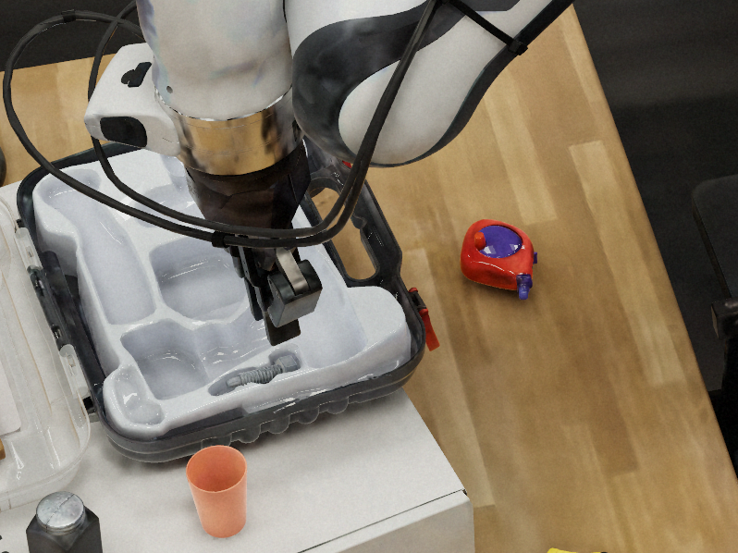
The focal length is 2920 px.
At what distance from the camera does the spot at (79,337) appear? Reply in plain English.
=> I'd estimate 2.01 meters.
At what distance from the camera does the orange cup at (215,471) appear? Reply in plain English.
=> I'd estimate 1.93 meters.
At what distance from the camera does the grey toy screw at (242,379) appear? Reply in plain English.
=> I'd estimate 1.94 meters.
At what distance from the camera does the spot at (204,527) appear? Reply in plain English.
=> I'd estimate 1.92 meters.
At what distance from the camera does the spot at (623,519) appear? Reply in plain English.
=> I'd estimate 2.06 meters.
